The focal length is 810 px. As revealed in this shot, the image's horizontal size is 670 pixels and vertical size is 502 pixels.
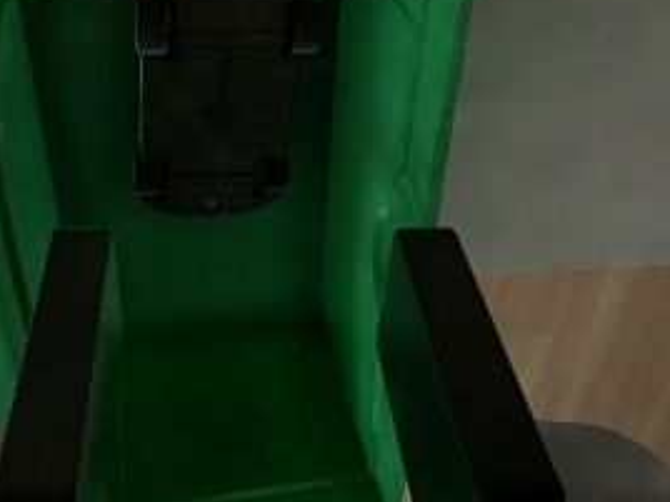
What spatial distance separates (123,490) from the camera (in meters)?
0.19

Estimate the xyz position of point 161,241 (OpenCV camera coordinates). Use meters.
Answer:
(-0.044, -0.003, 0.201)

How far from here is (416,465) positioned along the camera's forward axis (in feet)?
0.31

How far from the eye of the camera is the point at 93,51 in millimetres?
162

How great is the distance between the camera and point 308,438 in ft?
0.68

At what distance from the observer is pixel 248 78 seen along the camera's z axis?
149 mm

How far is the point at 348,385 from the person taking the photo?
215 millimetres

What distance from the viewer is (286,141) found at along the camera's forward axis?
0.545 ft

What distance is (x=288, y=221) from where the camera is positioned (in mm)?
208

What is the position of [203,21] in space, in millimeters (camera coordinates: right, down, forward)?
(-23, -40, 135)

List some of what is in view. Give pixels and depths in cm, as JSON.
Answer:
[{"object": "toy car", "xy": [268, 13], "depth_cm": 13.7}]
